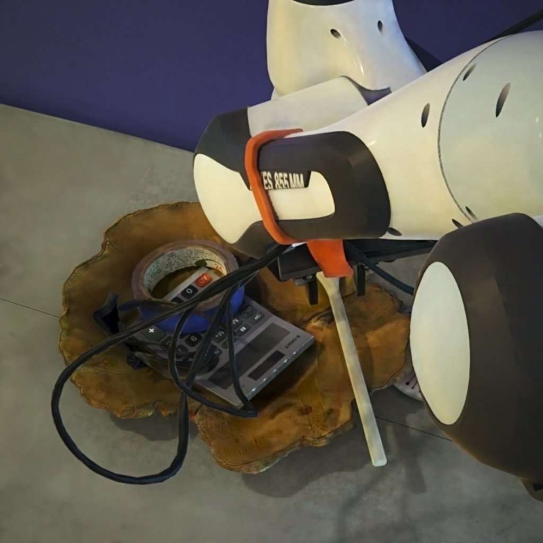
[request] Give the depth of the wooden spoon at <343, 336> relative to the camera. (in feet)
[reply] 4
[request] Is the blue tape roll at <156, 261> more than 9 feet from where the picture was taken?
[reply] No.
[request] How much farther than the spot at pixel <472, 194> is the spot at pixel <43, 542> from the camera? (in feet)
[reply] 2
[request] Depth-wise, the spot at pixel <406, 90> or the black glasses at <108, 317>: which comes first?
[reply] spot at pixel <406, 90>
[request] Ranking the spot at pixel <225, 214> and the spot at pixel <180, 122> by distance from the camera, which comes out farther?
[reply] spot at pixel <180, 122>
